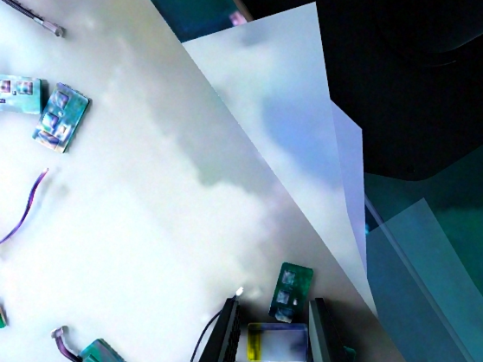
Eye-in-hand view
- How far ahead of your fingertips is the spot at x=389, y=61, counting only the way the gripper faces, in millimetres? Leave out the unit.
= 287
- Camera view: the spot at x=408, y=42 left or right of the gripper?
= right
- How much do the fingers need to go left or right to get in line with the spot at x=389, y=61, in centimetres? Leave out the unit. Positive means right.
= +17.8
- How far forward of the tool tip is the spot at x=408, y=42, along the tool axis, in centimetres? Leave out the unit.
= 26.9
